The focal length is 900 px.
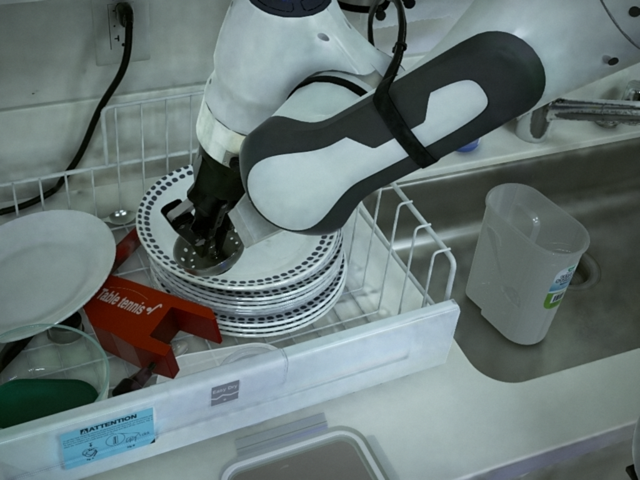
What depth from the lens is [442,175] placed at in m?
1.466

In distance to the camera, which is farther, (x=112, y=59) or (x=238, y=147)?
(x=112, y=59)

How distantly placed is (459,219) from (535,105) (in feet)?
3.189

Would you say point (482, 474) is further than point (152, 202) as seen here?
No

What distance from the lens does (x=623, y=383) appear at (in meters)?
1.151

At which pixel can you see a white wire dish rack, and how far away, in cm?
(414, 335), 101.9 cm

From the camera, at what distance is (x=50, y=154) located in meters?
1.268

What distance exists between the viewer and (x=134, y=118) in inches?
50.49

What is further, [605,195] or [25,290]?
[605,195]

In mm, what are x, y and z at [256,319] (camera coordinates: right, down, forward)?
(-79, 99, 1122)

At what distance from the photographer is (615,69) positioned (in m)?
0.575

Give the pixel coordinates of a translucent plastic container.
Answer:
(529,289)

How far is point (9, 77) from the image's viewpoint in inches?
46.32

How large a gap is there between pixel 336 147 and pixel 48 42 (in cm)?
67.2

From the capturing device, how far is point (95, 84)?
1.234m

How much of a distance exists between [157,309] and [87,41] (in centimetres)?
38.1

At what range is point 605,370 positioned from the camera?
116.4cm

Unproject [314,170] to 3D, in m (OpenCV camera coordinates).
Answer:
(-0.004, -0.050, 0.649)

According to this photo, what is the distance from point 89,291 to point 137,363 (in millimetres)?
105

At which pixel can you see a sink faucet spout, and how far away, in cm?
(563, 107), 146.8 cm
